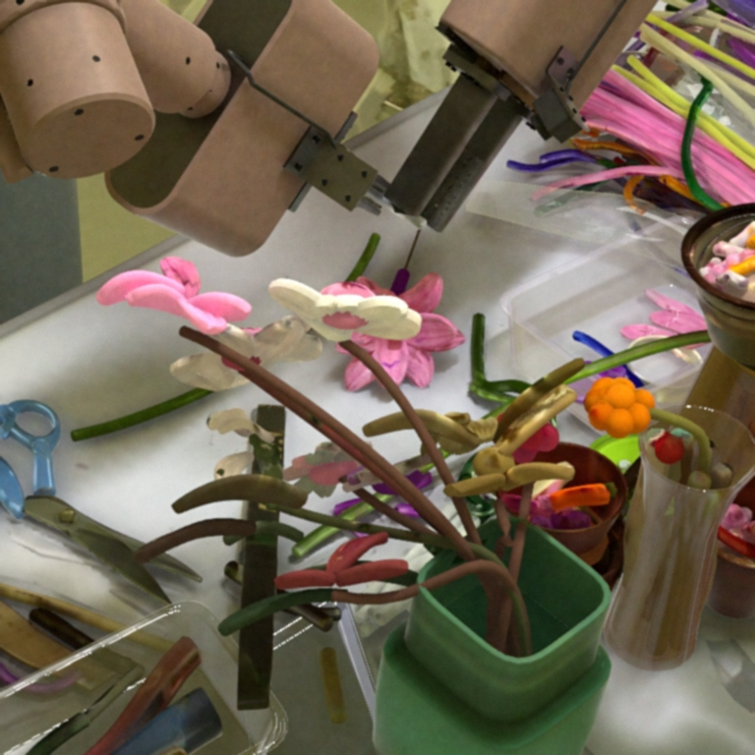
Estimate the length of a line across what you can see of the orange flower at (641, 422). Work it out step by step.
Actual span ≈ 8.9 cm
Edge pixels: (591, 388), (730, 484)
Span in the image = √((730 − 591)² + (484 − 388)²) = 169 px
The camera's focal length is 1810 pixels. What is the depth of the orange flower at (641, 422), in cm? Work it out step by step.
Distance = focal length × actual span ÷ span in the image = 1810 × 8.9 ÷ 169 = 95.3 cm
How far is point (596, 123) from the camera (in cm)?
129.4
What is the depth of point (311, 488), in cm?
94.8
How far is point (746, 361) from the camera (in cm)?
101.0
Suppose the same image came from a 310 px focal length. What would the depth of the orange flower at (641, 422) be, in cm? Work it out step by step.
Distance = focal length × actual span ÷ span in the image = 310 × 8.9 ÷ 169 = 16.3 cm
